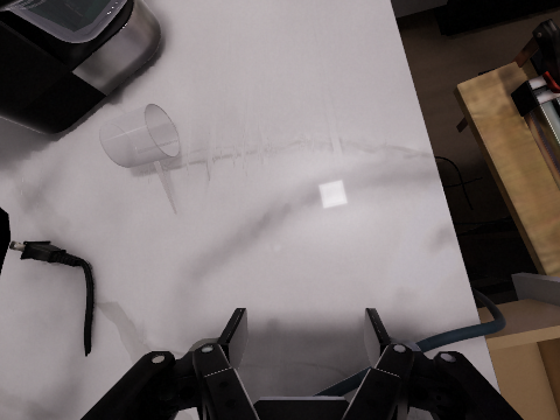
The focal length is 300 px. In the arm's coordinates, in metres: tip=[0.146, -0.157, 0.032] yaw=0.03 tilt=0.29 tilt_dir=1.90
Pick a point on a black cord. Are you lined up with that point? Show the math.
Black cord: at (32, 247)
Where the gripper would land: (315, 295)
Gap right in the image: about -0.252 m
Gap up in the image: about 0.042 m
Image right, in the arm's axes = (cos(yaw), sin(yaw)) = (cos(0.03), sin(0.03)) = (1.000, 0.030)
Image up, in the arm's axes = (-sin(yaw), cos(yaw)) = (-0.030, 1.000)
Move = gap right * image right + gap up * image up = -0.252 * (1.000, 0.030) + 0.042 * (-0.030, 1.000) = (-0.253, 0.034) m
New position = tip + move = (0.146, -0.157) + (-0.253, 0.034) = (-0.107, -0.123) m
Length of the move = sqrt((-0.253)^2 + 0.034^2) = 0.255 m
Lined up (within 0.02 m)? 0.255 >= 0.02, so no
